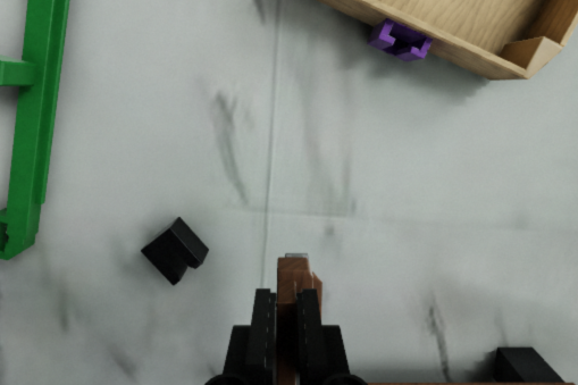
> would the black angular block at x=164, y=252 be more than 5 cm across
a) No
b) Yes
a
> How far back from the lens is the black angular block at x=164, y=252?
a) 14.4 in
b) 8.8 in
b
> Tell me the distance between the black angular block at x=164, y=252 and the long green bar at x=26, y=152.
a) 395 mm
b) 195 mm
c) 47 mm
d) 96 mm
d
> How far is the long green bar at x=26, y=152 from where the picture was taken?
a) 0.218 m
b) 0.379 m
a
